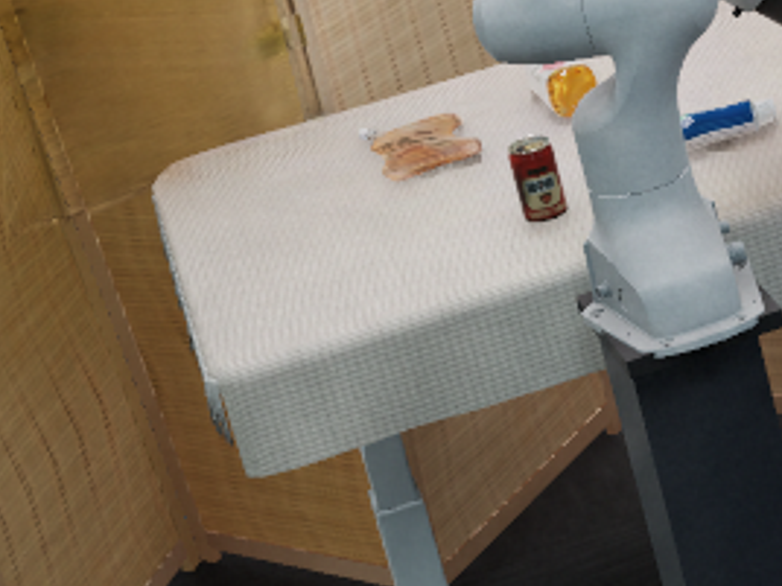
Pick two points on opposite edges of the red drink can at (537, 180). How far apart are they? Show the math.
Real size ≈ 9.9 cm
Edge pixels: (527, 137), (548, 221)
Size in the image = √((548 - 527)² + (221 - 137)²) = 87 px
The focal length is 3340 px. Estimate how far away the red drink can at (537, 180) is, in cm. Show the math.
Depth = focal length · real size / size in the image = 3340 · 9.9 / 87 = 380.1 cm
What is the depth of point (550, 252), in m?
3.737
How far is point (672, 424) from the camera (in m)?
3.487
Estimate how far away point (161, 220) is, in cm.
412.0
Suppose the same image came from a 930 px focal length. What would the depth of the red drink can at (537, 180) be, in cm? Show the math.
Depth = focal length · real size / size in the image = 930 · 9.9 / 87 = 105.8 cm
